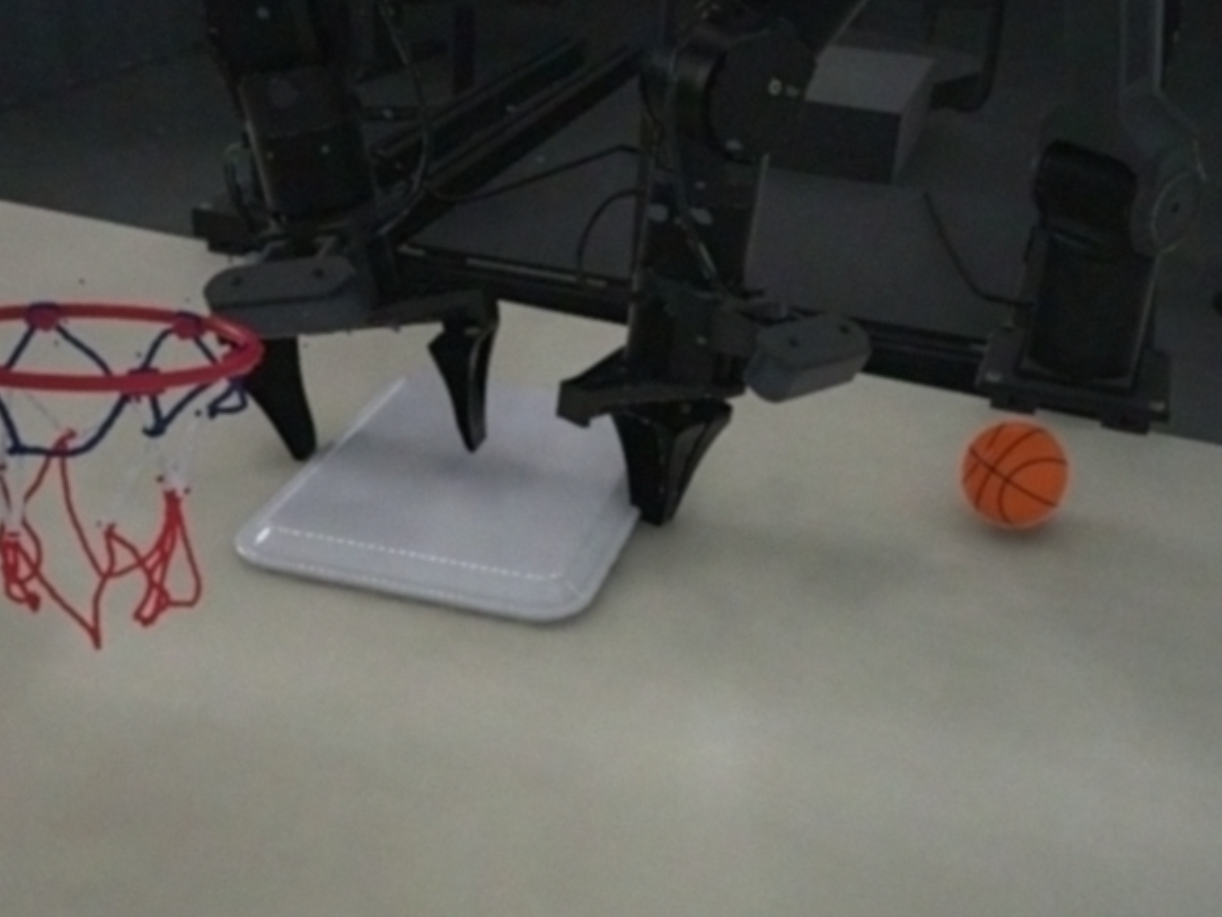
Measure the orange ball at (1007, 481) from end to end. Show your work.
Real size: about 5.9 cm
Edges: (977, 512), (1053, 436)
Size in the image = sqrt((1053 - 977)^2 + (512 - 436)^2) = 107 px
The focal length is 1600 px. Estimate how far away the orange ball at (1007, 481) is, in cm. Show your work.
Depth = focal length * real size / size in the image = 1600 * 5.9 / 107 = 88.2 cm
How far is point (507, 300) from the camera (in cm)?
126.0
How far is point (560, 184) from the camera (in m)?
1.458
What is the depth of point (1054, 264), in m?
1.023
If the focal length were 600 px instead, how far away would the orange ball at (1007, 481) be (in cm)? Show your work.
Depth = focal length * real size / size in the image = 600 * 5.9 / 107 = 33.1 cm
